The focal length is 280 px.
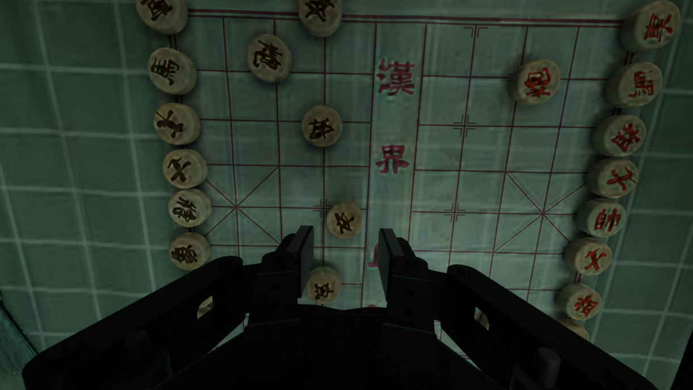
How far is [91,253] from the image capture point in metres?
0.200

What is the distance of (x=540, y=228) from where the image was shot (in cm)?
19.3

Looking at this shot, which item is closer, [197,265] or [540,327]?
[540,327]

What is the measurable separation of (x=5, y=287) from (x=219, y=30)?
0.251m

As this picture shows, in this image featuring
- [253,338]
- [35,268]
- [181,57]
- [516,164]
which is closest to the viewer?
[253,338]

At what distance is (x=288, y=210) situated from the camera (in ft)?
0.626

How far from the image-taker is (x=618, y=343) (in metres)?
0.215

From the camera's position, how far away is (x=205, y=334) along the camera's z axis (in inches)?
3.71

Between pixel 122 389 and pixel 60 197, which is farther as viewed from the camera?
pixel 60 197

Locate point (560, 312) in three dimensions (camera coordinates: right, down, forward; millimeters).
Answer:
(161, 88, 208)

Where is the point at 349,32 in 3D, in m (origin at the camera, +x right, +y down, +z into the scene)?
(0.002, -0.098, 0.165)

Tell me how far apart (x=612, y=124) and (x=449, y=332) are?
0.541 ft

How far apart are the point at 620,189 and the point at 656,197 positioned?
4.1 centimetres

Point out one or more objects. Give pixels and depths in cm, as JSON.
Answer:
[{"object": "xiangqi horse", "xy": [645, 77], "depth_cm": 15.9}, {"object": "xiangqi advisor", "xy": [187, 168], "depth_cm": 17.3}, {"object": "xiangqi chariot", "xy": [663, 18], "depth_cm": 15.2}, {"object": "xiangqi soldier", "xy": [317, 4], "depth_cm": 15.1}, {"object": "xiangqi cannon", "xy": [268, 67], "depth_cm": 15.9}]

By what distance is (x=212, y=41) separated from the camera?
6.55 inches

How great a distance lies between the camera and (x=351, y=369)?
0.061 meters

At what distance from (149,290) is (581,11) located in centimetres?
34.1

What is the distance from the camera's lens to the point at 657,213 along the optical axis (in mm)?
191
